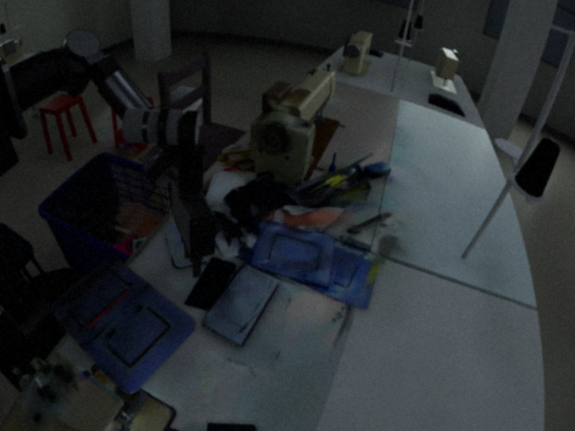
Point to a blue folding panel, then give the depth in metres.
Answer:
(133, 325), 0.572 metres

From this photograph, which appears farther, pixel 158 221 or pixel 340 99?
pixel 340 99

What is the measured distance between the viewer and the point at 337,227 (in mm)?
846

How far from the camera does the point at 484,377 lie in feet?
1.821

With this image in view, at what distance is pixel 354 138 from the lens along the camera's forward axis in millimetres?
1219

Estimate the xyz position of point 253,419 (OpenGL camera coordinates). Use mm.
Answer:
(-54, -348, -477)

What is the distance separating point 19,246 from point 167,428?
1.062 meters

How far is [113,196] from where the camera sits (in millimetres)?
1277

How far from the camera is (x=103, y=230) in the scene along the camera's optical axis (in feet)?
3.689

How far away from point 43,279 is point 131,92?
91.8 cm

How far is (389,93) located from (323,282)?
1.378 m

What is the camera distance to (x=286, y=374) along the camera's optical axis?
54.7 cm

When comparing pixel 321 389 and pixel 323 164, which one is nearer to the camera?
pixel 321 389

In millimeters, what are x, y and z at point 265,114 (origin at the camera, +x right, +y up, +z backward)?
(-59, 281, -875)

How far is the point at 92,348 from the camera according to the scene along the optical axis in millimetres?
517

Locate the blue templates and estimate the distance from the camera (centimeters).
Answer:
(277,255), 74.1 centimeters

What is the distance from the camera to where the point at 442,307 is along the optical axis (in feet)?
2.251

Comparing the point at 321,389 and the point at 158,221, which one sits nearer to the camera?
the point at 321,389

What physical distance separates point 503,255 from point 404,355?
1.683ft
